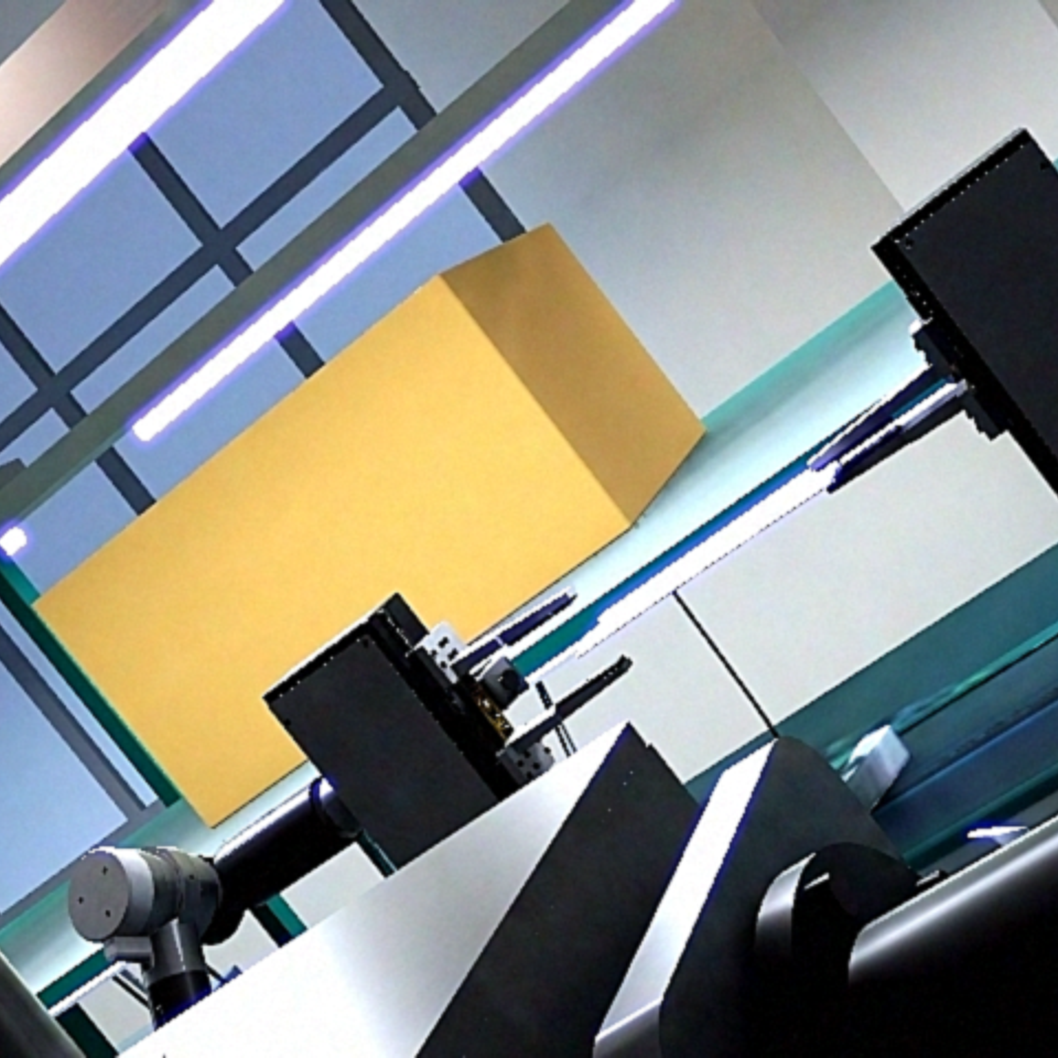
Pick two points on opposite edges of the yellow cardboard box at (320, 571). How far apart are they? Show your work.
Actual size ~ 59.2 cm
Opposite edges: (128, 725), (628, 325)
Apparent size = sqrt((628 - 128)**2 + (725 - 325)**2) = 640 px
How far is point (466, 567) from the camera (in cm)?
159.5
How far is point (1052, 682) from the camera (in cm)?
197.9
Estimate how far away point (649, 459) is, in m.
1.685
